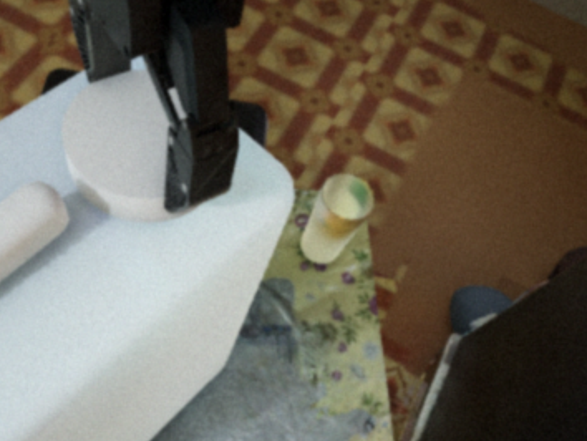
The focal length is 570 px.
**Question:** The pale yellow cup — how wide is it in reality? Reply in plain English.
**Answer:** roughly 6.1 cm

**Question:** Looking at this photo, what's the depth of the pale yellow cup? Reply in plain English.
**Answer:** About 74.6 cm.

